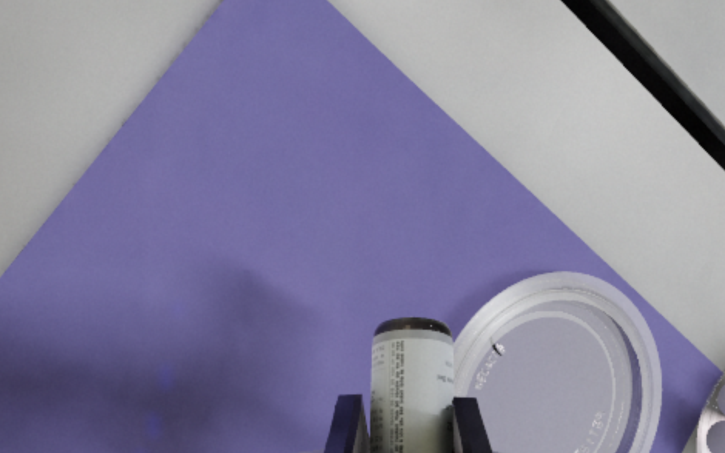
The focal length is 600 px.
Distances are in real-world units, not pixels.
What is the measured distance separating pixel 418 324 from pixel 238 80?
0.122 meters

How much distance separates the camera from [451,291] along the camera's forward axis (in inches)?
10.62

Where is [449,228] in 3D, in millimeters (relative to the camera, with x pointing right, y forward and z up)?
(40, 268, -1)

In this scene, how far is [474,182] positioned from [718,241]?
0.531 ft

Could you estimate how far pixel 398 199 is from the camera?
0.260 metres

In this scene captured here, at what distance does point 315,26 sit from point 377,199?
73 mm

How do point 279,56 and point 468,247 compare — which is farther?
point 468,247

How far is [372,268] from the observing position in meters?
0.257

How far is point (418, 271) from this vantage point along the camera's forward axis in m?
0.264

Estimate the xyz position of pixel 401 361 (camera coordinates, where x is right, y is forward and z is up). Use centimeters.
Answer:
(1.1, 16.5, -3.7)

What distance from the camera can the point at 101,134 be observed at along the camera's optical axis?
0.732 ft

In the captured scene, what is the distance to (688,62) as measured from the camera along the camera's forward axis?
31.2 centimetres

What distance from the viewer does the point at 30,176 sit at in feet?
0.711

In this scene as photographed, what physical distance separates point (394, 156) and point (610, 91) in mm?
123

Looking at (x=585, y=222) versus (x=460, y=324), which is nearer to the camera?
(x=460, y=324)

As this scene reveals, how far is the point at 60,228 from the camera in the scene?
21.8 cm

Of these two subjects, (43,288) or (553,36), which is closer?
(43,288)
